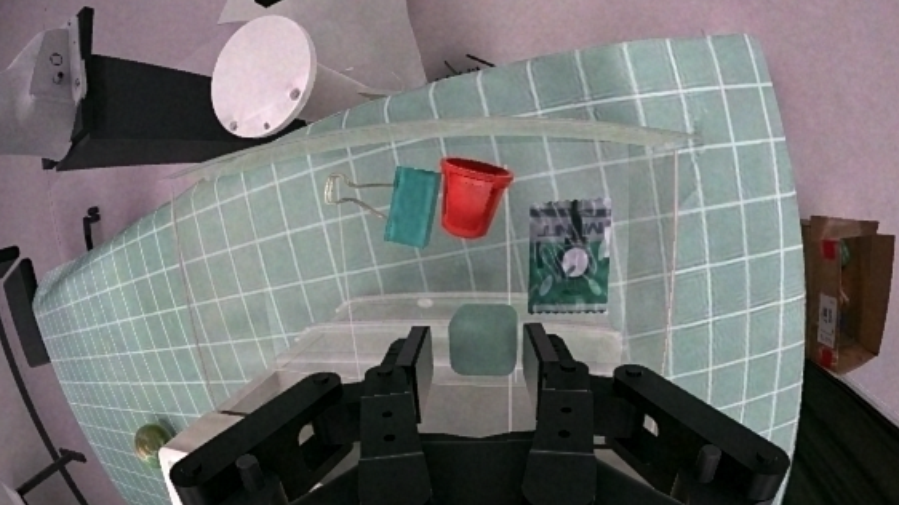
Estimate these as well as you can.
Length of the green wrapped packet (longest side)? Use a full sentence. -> The object referred to as the green wrapped packet is roughly 5.0 centimeters long.
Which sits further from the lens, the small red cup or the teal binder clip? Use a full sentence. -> Given the teal binder clip and the small red cup, the farther one from the lens is the teal binder clip.
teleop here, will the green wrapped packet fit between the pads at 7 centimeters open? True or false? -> True.
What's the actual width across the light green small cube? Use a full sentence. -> The width across the light green small cube works out to 2.8 centimeters.
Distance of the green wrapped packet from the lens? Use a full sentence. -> In camera coordinates, the green wrapped packet has a depth of 16.4 centimeters.
